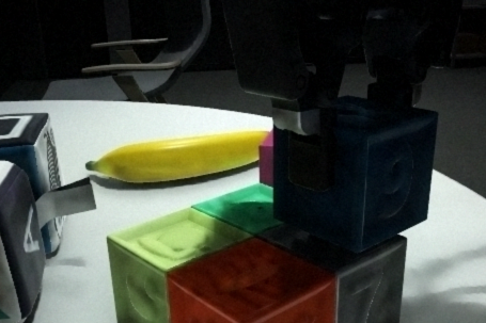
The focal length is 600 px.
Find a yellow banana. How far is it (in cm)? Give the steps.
Pixel: (172, 166)
Opposite edges: (176, 138), (180, 178)
Span in pixels = sqrt((180 - 176)^2 + (178 - 138)^2) = 40 px
Physical span ≈ 3.5 cm
Distance from the camera = focal length * physical span / span in pixels = 600 * 3.5 / 40 = 52.5 cm
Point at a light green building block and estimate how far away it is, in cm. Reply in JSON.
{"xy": [140, 284], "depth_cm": 29.6}
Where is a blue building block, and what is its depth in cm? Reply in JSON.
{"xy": [376, 190], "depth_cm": 25.9}
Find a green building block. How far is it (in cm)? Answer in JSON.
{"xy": [248, 204], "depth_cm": 34.2}
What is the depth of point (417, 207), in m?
0.28
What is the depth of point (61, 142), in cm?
64.9
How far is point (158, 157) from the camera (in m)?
0.51
